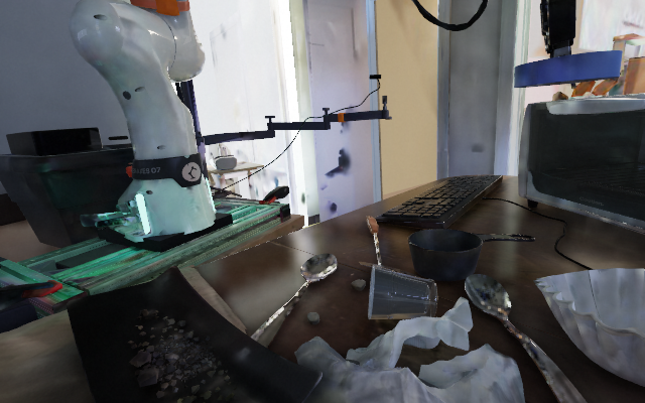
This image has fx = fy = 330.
20 mm wide hole, the blue tape roll pass or not
Answer yes or no.
no

Report the depth value at the blue tape roll. I need it in millimeters.
373 mm

Using depth, how far is the small clear cup @ 389,285 from the blue tape roll @ 572,73 (millimeters)?
320 mm

Checking: how far is the small clear cup @ 389,285 from my camera right now (millimeters)?
310 mm

